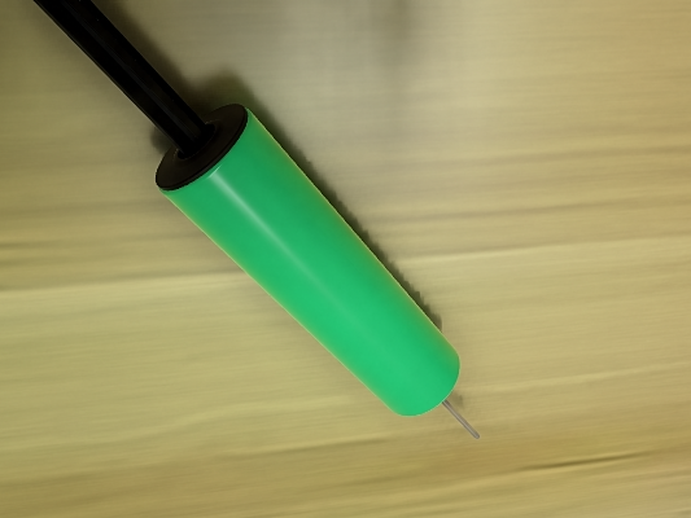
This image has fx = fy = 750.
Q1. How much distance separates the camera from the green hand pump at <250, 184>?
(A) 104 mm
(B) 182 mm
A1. (B)

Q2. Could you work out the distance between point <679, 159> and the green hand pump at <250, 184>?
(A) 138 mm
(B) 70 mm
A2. (A)

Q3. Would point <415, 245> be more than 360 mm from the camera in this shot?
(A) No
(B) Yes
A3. (A)

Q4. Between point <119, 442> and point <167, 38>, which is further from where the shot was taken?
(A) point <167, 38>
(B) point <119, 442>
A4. (B)

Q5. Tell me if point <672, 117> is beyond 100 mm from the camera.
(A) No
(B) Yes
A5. (B)

